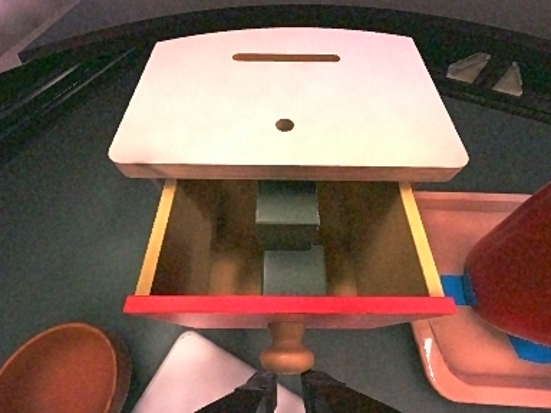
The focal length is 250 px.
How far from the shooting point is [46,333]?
0.14 metres

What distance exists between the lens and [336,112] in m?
0.12

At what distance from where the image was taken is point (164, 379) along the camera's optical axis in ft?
0.51

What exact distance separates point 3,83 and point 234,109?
375mm

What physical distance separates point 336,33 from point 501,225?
15.0 centimetres

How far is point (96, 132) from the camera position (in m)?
0.26

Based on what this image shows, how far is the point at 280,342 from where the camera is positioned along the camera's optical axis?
0.11 metres

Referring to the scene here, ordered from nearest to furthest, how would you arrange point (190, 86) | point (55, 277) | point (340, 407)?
point (340, 407) < point (190, 86) < point (55, 277)

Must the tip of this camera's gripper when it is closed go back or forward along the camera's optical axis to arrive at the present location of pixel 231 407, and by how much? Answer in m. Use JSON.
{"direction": "back", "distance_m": 0.046}

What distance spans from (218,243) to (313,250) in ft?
0.25

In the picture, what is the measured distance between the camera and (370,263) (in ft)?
0.48

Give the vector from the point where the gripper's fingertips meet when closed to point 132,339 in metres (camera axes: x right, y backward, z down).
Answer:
(-0.103, -0.043, 0.004)

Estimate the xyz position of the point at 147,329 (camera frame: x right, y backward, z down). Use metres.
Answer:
(-0.088, -0.172, 0.084)

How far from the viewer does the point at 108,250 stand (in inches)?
7.88

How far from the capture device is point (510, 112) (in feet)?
0.92

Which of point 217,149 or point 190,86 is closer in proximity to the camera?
point 217,149

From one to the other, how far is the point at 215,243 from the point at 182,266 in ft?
0.21

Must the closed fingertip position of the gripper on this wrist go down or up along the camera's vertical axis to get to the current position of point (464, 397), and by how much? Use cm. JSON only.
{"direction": "down", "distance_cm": 2.5}

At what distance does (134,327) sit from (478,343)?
233mm

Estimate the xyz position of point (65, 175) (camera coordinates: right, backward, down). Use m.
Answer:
(-0.197, -0.236, -0.029)

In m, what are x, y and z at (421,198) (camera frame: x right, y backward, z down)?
(0.123, -0.211, -0.007)

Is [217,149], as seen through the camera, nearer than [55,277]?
Yes

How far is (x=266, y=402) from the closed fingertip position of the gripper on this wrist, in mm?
32

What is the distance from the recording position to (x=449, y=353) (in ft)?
0.54

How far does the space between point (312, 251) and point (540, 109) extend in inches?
12.45

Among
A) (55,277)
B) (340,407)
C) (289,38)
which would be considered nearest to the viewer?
(340,407)
